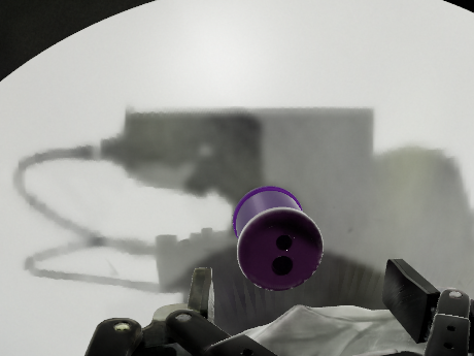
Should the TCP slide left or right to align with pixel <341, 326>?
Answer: Right, I think.
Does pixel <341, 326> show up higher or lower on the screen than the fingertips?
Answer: In the camera image, pixel <341, 326> appears lower than the fingertips.
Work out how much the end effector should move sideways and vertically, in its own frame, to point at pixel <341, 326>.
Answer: It's 3.0 centimetres right and 4.0 centimetres down in the gripper's frame.
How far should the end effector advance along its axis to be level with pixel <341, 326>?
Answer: 1.4 centimetres more.
